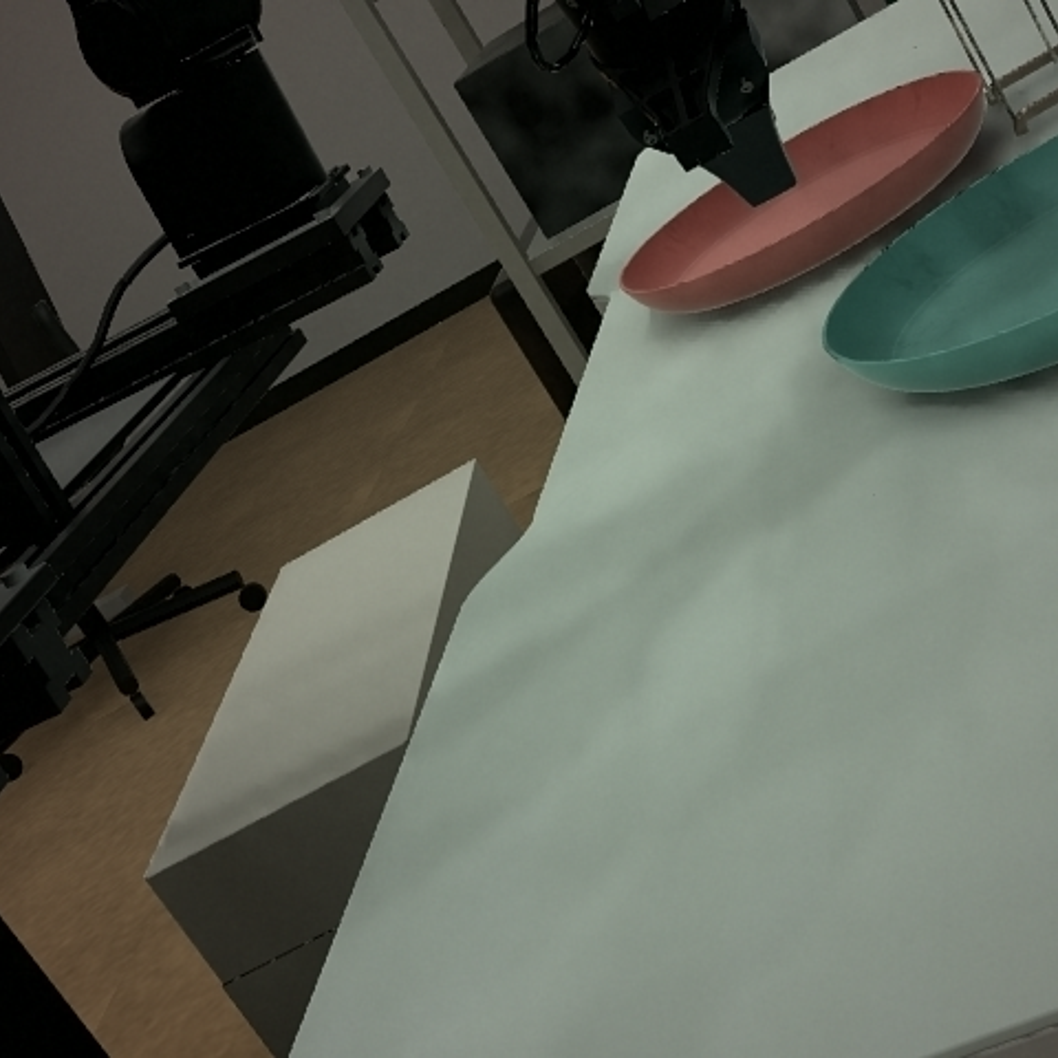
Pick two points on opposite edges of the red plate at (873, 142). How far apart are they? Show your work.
Physical span ≈ 18.5 cm
Opposite edges: (638, 301), (984, 93)
Apparent span = √((984 - 638)² + (301 - 93)²) = 404 px
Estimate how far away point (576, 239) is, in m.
2.77
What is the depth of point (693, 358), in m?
0.93
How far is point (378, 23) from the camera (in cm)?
267.8
